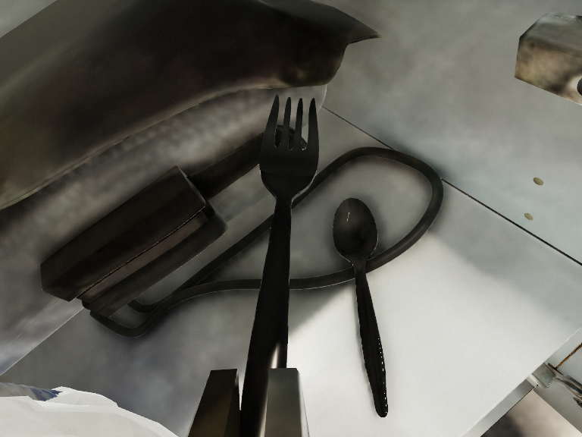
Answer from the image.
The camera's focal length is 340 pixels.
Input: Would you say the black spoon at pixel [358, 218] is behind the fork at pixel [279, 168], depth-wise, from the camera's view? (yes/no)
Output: Yes.
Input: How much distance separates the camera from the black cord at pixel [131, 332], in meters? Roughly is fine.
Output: About 0.26 meters.
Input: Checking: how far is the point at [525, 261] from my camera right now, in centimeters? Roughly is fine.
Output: About 19 centimeters.
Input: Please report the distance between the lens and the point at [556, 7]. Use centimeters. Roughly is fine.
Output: About 11 centimeters.
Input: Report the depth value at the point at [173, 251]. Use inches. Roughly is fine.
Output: About 8 inches.
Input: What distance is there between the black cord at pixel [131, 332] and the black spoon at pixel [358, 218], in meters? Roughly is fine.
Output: About 0.19 meters.
